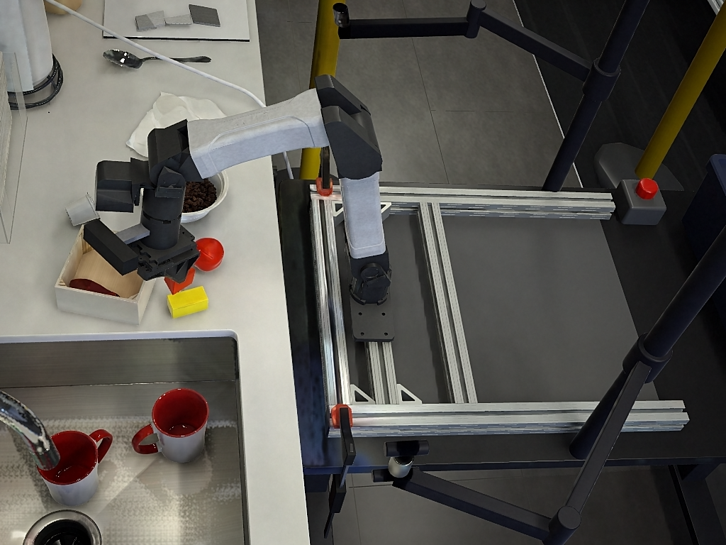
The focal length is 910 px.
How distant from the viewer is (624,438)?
152.3 cm

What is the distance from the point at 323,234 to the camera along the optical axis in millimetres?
1660

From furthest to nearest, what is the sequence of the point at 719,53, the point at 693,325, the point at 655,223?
1. the point at 719,53
2. the point at 655,223
3. the point at 693,325

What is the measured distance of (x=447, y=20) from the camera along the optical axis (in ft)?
5.407

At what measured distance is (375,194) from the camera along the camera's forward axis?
132.8 cm

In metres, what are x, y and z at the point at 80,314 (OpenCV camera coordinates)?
(-0.454, 0.067, 1.464)

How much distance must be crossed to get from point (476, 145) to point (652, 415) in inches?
67.90

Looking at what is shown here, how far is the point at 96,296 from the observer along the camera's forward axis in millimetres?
1421

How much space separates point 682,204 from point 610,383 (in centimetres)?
50.4

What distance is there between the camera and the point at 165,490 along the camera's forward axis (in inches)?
58.49

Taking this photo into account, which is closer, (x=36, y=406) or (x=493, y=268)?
(x=36, y=406)

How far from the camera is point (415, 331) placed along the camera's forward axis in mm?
1592

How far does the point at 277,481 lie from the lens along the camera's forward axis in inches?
52.77

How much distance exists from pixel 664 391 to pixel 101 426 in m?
0.971

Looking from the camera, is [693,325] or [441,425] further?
[693,325]

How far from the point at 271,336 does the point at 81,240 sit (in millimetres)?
350

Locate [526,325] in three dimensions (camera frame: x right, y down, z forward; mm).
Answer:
(293, 95, 1635)
